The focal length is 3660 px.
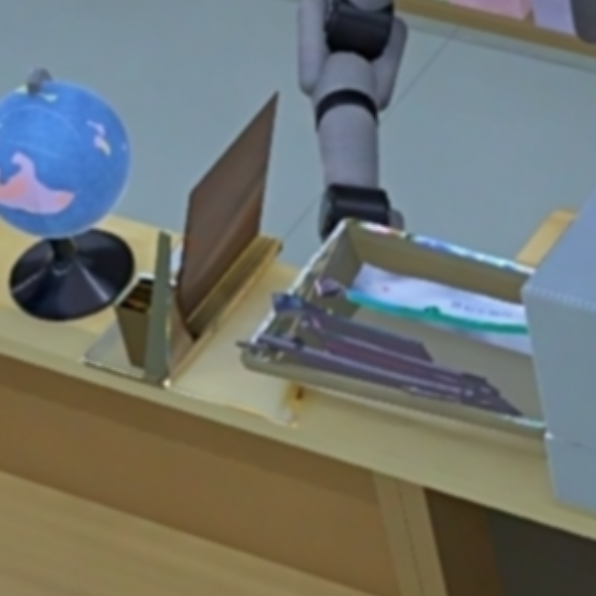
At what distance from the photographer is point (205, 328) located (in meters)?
3.46

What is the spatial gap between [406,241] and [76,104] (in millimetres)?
330

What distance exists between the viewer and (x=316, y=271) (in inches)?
133.42

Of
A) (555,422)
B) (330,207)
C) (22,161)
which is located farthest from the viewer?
(330,207)

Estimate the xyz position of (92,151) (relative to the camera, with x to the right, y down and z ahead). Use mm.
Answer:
(-189, -135, 3375)

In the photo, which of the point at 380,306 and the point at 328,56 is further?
the point at 328,56

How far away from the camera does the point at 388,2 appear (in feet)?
12.39

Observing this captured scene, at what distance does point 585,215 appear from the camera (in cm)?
310.3

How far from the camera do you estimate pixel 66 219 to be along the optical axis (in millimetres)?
3393

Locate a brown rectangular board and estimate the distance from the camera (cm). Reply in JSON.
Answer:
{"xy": [231, 217], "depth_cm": 343.8}

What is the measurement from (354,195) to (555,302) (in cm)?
58.2

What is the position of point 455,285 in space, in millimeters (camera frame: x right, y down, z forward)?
(146, -12, 3391)

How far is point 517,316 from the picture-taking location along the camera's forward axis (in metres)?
3.28

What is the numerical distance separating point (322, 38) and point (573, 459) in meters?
0.76

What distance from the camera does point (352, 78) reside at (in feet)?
12.25

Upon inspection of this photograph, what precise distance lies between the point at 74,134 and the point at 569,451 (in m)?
0.56

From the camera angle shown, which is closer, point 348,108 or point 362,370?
point 362,370

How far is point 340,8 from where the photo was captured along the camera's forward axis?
3.76 m
